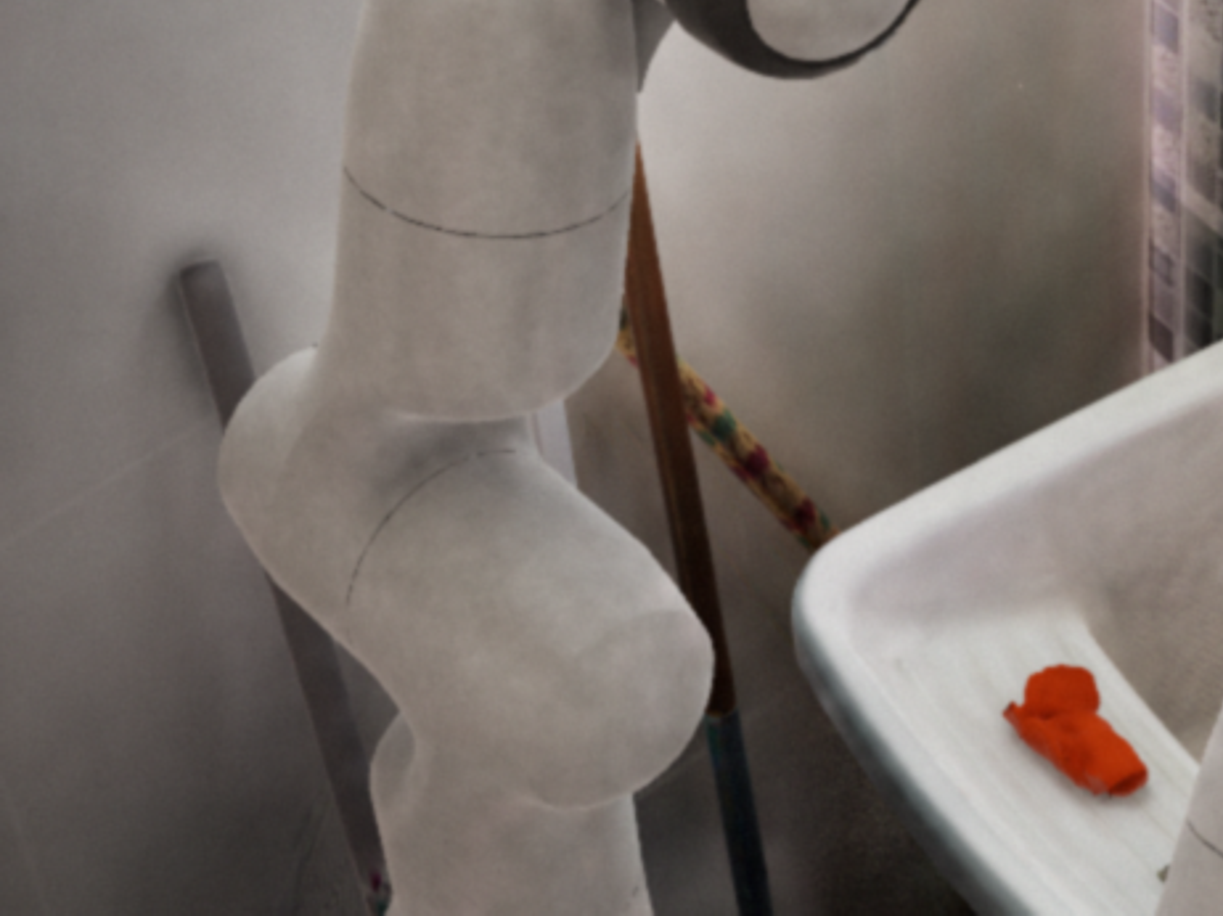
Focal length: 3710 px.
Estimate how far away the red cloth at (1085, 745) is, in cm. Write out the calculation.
Real size ≈ 8.3 cm
Edges: (1032, 673), (1124, 796)
Size in pixels = √((1124 − 1032)² + (796 − 673)²) = 154 px
Depth = focal length × real size ÷ size in pixels = 3710 × 8.3 ÷ 154 = 200.0 cm
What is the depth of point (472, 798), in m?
1.492
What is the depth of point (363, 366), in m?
1.407
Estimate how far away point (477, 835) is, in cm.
152.9
